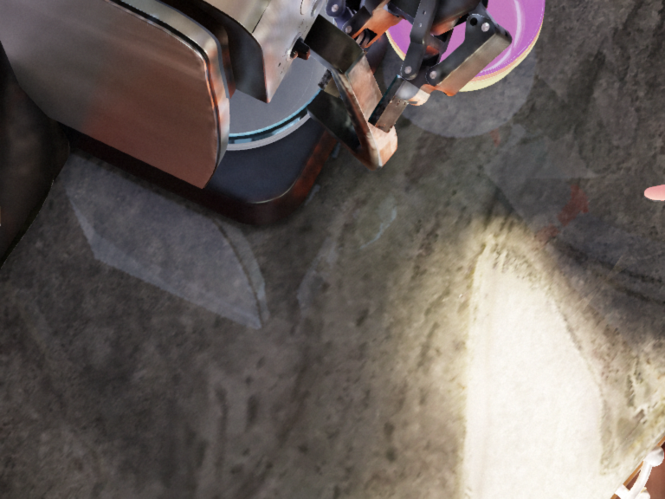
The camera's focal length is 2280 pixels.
Which is closer to where the photo was taken from, the point at (221, 13) or the point at (332, 100)?
the point at (221, 13)
Which is closer to where the photo was taken from, the point at (191, 41) or the point at (7, 156)?
the point at (191, 41)
Measure the point at (221, 13) to the point at (7, 156), straight line. A rough figure will do.
1 foot
please estimate depth for the point at (304, 153)
A rough figure will do.
5 feet
Find the distance between the point at (321, 113) and the camera. A rough figure will do.
5 feet
The point at (41, 189) — depth? A rough figure will do.
6 feet
